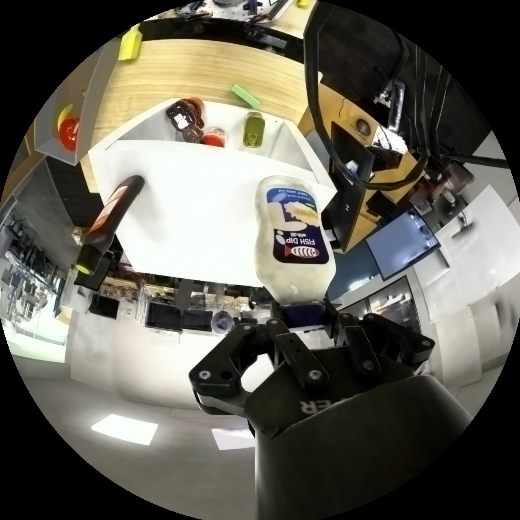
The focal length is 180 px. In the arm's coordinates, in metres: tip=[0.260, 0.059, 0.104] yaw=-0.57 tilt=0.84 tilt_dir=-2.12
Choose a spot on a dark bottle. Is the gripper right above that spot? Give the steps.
Dark bottle: pixel (125, 193)
Spot straight below the gripper: (287, 229)
Offset right in the image ≈ -0.212 m
Offset up in the image ≈ 0.054 m
Image right, in the arm's axes = (cos(yaw), sin(yaw)) = (cos(-0.57), sin(-0.57)) = (0.842, -0.540)
Image up, in the arm's axes = (-sin(yaw), cos(yaw)) = (0.540, 0.842)
Move = offset right * image right + offset up * image up = -0.212 * (0.842, -0.540) + 0.054 * (0.540, 0.842) = (-0.149, 0.160) m
New position = tip + move = (0.260, 0.059) + (-0.149, 0.160) = (0.111, 0.219) m
Length of the move = sqrt((-0.149)^2 + 0.160^2) = 0.219 m
Lined up (within 0.02 m)? 0.219 >= 0.02, so no
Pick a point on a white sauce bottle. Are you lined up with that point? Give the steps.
White sauce bottle: pixel (285, 238)
Spot straight below the gripper: (287, 229)
Offset right in the image ≈ -0.010 m
Offset up in the image ≈ 0.038 m, ignoring height (the point only appears below the landing spot because of the viewpoint)
Image right, in the arm's axes = (cos(yaw), sin(yaw)) = (cos(-0.57), sin(-0.57)) = (0.842, -0.540)
Image up, in the arm's axes = (-sin(yaw), cos(yaw)) = (0.540, 0.842)
Move = offset right * image right + offset up * image up = -0.010 * (0.842, -0.540) + 0.038 * (0.540, 0.842) = (0.012, 0.037) m
New position = tip + move = (0.260, 0.059) + (0.012, 0.037) = (0.272, 0.096) m
Length of the move = sqrt(0.012^2 + 0.037^2) = 0.039 m
Lined up (within 0.02 m)? 0.039 >= 0.02, so no
